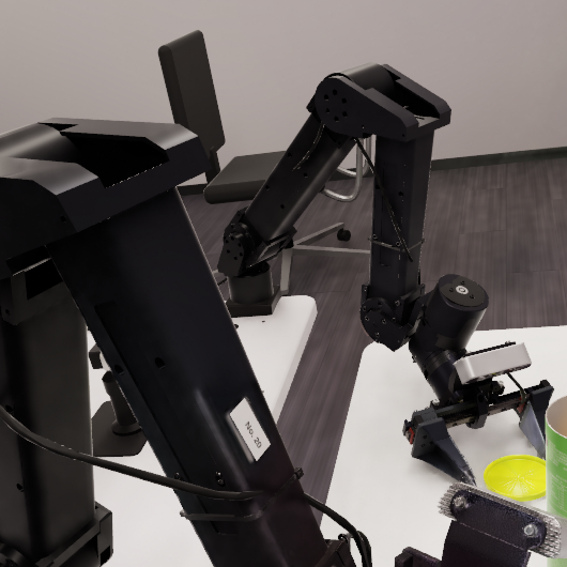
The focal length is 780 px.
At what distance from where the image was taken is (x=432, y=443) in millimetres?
820

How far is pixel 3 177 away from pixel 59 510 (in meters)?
0.240

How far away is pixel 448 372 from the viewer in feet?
2.792

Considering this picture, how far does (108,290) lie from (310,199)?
67.2 cm

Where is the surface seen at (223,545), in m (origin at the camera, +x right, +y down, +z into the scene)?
(-0.029, 0.124, 0.360)

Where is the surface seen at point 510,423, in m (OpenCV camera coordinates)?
(0.264, 0.162, 0.887)

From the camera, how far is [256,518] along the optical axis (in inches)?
13.29

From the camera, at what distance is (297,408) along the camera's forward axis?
2.260m

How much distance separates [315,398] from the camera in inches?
90.28

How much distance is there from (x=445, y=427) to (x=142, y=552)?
1.093ft

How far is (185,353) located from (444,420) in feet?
1.833

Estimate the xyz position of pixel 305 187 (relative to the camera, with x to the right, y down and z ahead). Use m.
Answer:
(0.026, -0.109, 0.929)

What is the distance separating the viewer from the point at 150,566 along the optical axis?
0.640 m

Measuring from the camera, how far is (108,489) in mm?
755

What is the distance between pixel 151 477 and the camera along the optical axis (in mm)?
311

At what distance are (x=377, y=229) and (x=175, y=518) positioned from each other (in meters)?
0.388

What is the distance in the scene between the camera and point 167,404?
33.8 centimetres

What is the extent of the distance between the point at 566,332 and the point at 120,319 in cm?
86.3
